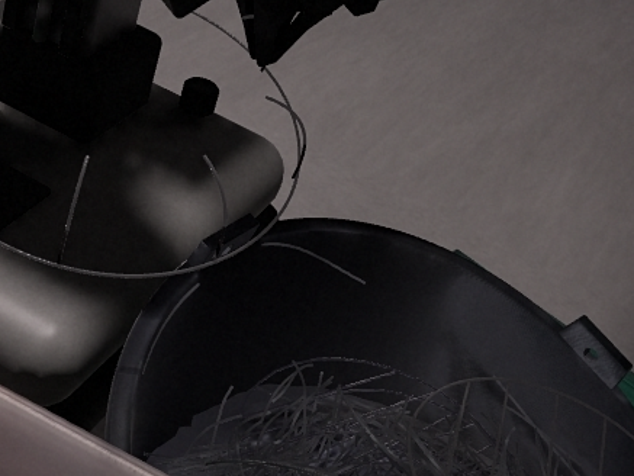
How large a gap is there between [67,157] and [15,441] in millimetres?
678

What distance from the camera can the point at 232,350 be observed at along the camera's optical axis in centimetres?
90.4

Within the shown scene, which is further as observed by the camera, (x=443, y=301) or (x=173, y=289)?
(x=443, y=301)

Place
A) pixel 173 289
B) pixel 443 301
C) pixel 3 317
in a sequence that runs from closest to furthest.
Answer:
pixel 173 289 < pixel 443 301 < pixel 3 317

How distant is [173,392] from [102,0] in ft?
1.690

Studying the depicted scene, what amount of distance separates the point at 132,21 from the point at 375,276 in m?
0.524

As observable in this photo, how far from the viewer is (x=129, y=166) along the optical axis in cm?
129.4

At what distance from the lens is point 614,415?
92.8cm

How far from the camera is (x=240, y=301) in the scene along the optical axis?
876 millimetres

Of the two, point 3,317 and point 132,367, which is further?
point 3,317

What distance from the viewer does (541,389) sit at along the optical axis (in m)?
0.951

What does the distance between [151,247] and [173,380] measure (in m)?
0.367

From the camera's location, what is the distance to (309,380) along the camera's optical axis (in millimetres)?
956

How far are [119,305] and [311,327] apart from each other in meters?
0.265

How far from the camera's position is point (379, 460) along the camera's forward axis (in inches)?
34.37

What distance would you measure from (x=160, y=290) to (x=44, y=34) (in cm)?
55.6

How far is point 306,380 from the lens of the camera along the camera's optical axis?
95.5cm

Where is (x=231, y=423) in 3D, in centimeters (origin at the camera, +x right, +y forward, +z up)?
(-5.8, 89.0, -12.6)

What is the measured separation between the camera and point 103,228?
1200 mm

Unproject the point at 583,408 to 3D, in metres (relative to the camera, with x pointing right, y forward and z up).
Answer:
(0.187, 0.938, -0.119)

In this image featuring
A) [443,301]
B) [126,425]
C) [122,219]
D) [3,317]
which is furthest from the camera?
[122,219]

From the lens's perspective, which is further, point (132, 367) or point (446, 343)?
point (446, 343)

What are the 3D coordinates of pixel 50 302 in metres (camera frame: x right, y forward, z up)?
(-0.226, 1.096, -0.055)
